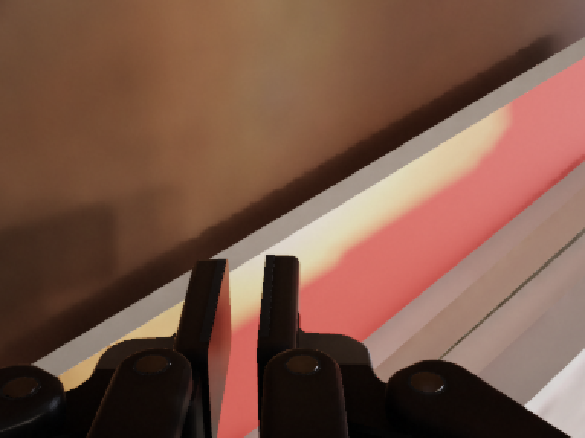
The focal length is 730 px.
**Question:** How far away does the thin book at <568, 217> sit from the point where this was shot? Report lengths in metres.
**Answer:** 0.241 metres

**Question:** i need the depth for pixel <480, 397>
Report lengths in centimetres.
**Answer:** 10.3 centimetres

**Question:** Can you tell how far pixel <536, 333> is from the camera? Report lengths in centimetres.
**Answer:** 21.5 centimetres

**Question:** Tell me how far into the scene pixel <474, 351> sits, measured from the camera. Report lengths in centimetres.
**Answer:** 21.9 centimetres

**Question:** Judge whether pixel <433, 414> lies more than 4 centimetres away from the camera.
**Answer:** yes

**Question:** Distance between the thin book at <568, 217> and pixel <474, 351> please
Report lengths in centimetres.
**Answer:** 5.9 centimetres

